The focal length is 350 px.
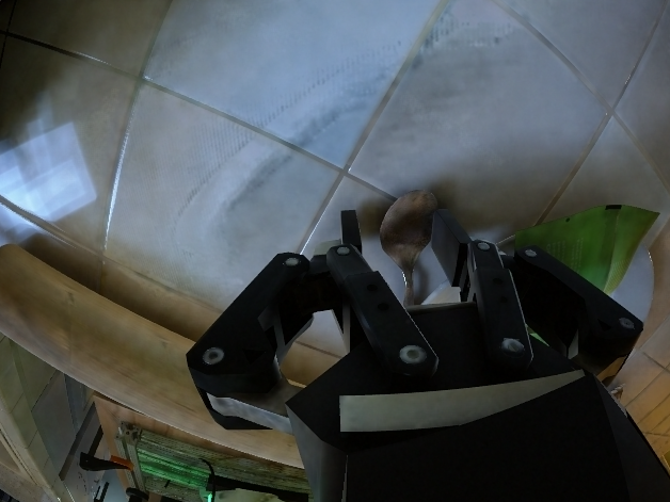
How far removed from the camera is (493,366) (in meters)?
0.07

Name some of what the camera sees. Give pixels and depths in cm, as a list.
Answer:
- spoon (408, 235): 17.8 cm

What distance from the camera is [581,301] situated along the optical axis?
9.4 centimetres

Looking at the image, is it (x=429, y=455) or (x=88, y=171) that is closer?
(x=429, y=455)

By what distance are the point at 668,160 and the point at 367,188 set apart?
0.21m

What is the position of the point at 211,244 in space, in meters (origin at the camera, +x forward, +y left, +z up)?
(0.182, 0.067, 0.003)

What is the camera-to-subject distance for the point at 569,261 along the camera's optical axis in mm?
141

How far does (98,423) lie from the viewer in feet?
3.06

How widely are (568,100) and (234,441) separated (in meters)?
0.27

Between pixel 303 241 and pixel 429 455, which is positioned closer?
pixel 429 455

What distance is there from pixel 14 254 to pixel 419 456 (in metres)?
0.25

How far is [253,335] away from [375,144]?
0.350 ft

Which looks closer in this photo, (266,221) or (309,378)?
(266,221)

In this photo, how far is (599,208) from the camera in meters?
0.13

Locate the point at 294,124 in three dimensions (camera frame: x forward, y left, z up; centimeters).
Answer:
(15.1, 1.8, 5.8)

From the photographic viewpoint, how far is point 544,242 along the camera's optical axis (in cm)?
14.1

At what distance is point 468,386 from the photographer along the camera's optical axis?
0.07 m

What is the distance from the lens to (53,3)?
10.8cm
